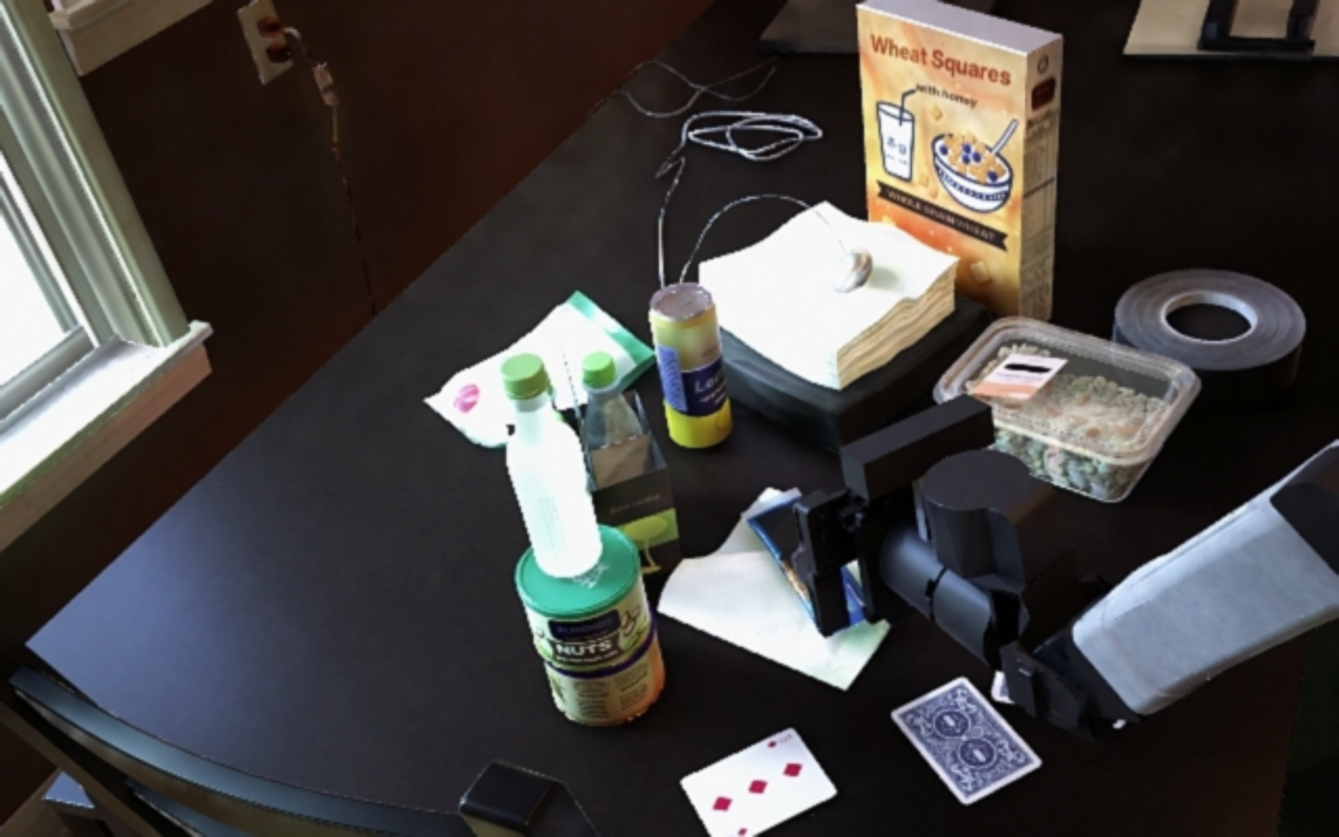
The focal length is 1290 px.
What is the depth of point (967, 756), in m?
0.869
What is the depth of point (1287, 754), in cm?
83.9
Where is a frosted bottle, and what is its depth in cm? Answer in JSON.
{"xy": [561, 496], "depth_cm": 82.8}
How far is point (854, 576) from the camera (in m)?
0.992
